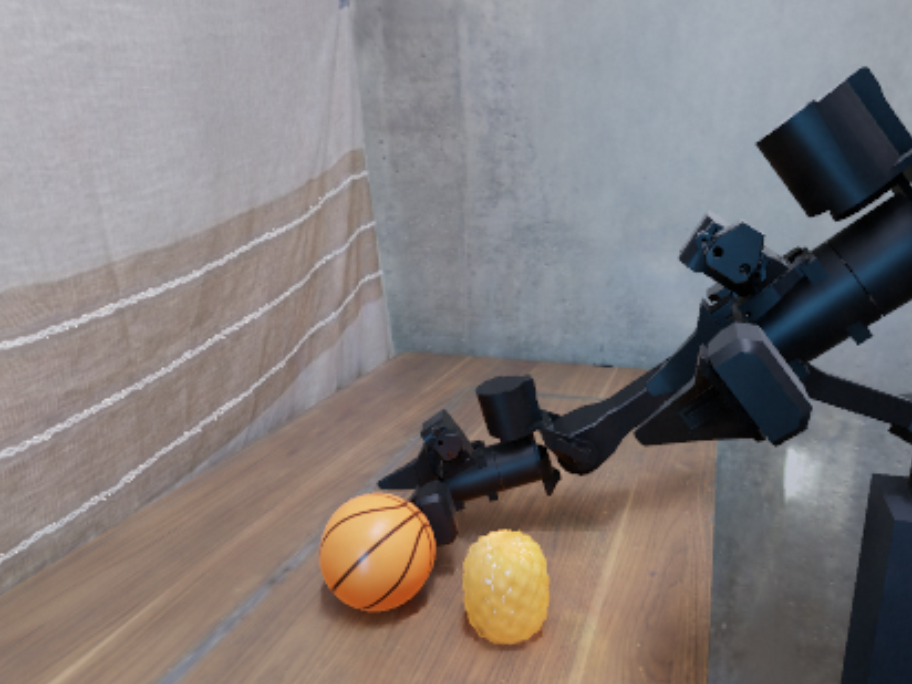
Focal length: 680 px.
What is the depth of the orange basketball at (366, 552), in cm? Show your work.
Actual size ≈ 11.5 cm
Edges: (318, 552), (436, 552)
Size in the image = 436 − 318 = 118 px
Depth = focal length × actual size ÷ size in the image = 680 × 11.5 ÷ 118 = 66.3 cm
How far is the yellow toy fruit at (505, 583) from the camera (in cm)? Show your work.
Actual size ≈ 10.5 cm
Edges: (505, 529), (505, 644)
Size in the image = 644 − 529 = 115 px
Depth = focal length × actual size ÷ size in the image = 680 × 10.5 ÷ 115 = 62.1 cm
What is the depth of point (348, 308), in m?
1.439
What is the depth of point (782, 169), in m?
0.394
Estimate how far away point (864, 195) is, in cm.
37.3
